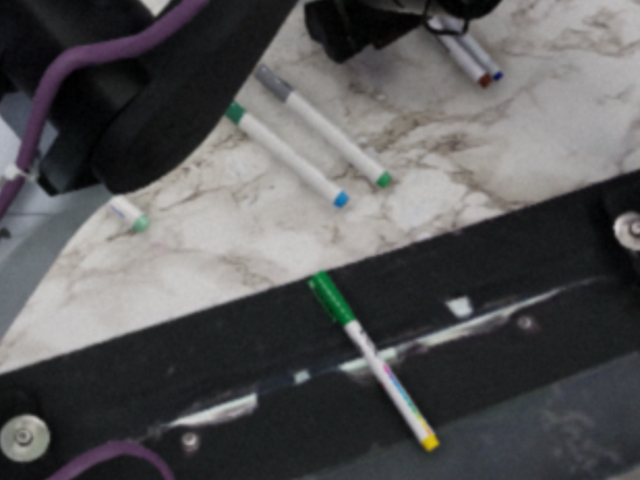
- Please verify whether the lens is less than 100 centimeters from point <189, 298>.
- yes
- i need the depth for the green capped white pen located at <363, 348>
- 84.4 centimeters
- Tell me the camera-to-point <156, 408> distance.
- 82.2 centimeters
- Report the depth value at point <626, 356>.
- 87.1 centimeters
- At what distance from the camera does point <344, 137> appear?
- 89.6 centimeters
